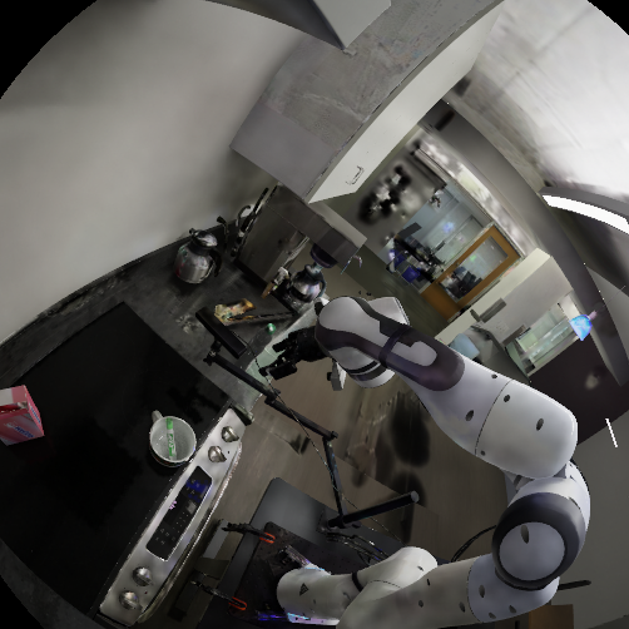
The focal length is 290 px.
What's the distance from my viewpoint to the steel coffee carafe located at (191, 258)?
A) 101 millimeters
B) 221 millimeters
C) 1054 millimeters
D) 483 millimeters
C
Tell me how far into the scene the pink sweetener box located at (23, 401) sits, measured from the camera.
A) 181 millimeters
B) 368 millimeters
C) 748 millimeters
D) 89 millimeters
B
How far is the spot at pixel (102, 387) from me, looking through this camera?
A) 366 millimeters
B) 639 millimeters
B
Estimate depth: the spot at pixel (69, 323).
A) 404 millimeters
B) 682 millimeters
B
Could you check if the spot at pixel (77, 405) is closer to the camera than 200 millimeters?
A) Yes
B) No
B
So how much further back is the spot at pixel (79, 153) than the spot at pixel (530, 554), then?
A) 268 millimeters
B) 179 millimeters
A
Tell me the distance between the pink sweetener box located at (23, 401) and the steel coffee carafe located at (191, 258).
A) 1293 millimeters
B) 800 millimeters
B
